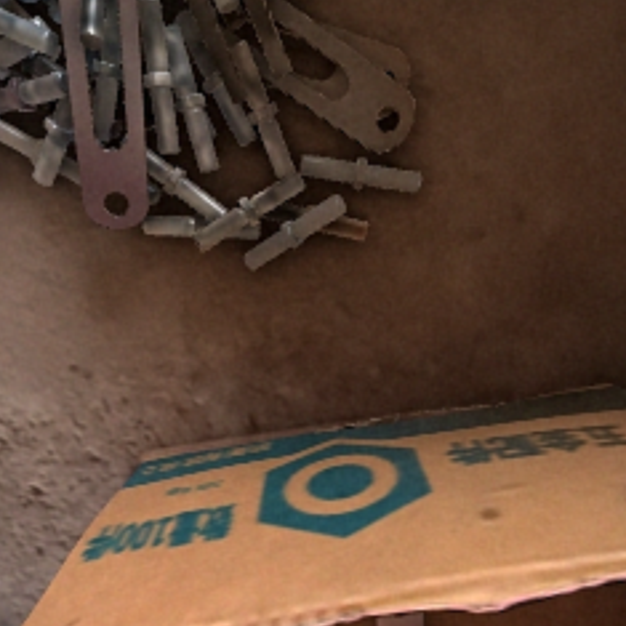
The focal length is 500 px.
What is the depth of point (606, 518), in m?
0.141
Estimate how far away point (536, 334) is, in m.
0.237
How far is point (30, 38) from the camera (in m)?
0.179
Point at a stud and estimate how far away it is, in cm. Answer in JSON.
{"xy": [331, 171], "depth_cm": 20.9}
